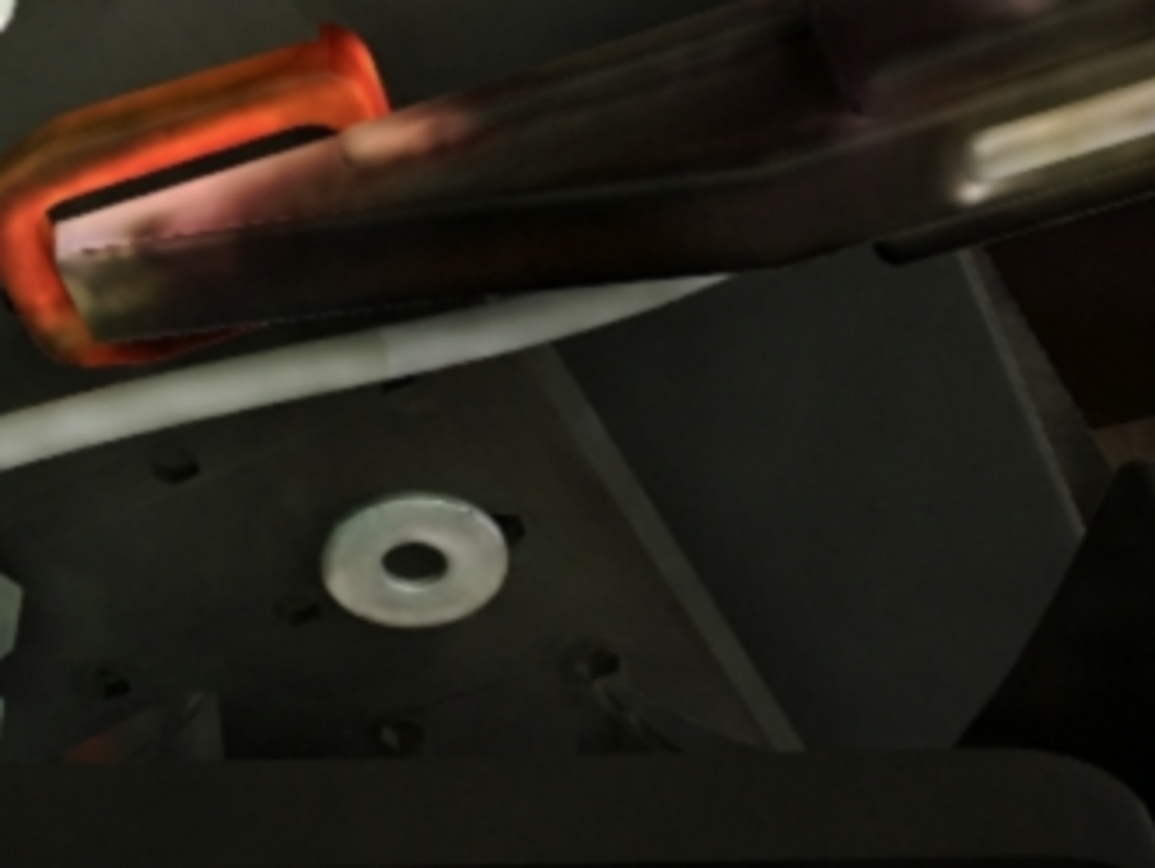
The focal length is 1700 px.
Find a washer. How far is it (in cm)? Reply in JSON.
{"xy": [470, 530], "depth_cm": 18.0}
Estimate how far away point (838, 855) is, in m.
0.038
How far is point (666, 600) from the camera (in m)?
0.191
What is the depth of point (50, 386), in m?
0.170
